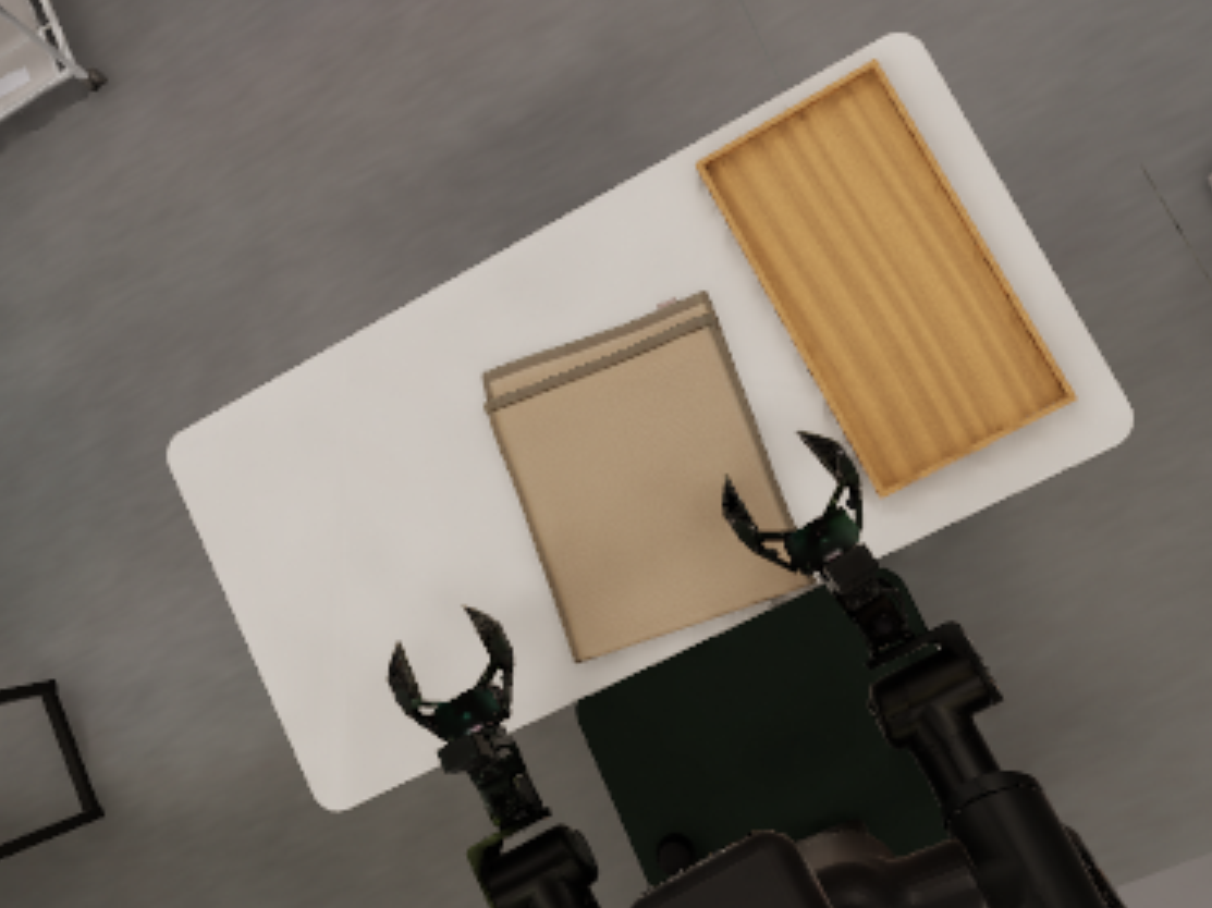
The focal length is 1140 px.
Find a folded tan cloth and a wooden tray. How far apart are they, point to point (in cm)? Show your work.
Folded tan cloth: at (606, 413), depth ≈ 152.8 cm
Wooden tray: at (834, 207), depth ≈ 147.3 cm
Gap in the image plane ≈ 39.4 cm
Depth gap = 152.8 − 147.3 = 5.5 cm
Distance = √(gap in the image plane² + depth gap²) = √(39.4² + 5.5²) = 39.8 cm
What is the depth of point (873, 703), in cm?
123.6
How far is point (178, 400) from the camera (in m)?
2.574
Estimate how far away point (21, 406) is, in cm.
266.9
